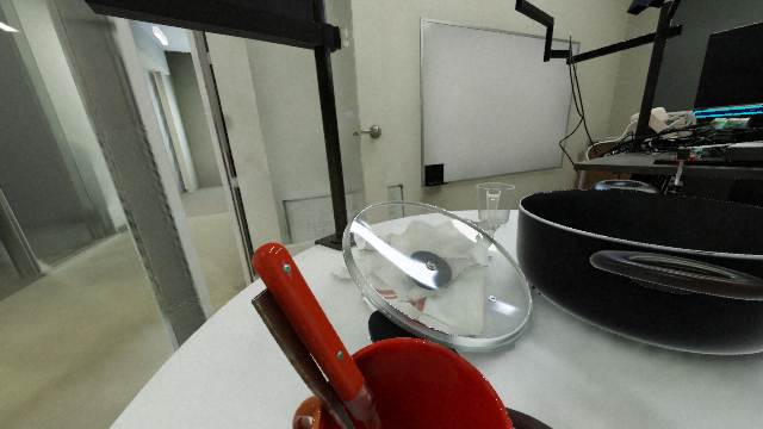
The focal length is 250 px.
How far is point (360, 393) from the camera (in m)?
0.122
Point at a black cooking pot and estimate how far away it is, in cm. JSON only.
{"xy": [636, 285], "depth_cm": 21.3}
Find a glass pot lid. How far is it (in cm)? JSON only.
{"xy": [397, 272], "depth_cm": 30.1}
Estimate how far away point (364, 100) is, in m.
1.542
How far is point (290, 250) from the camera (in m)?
1.571
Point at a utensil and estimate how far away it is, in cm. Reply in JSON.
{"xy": [272, 309], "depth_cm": 11.3}
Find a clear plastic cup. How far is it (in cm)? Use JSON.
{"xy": [501, 197], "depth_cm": 53.6}
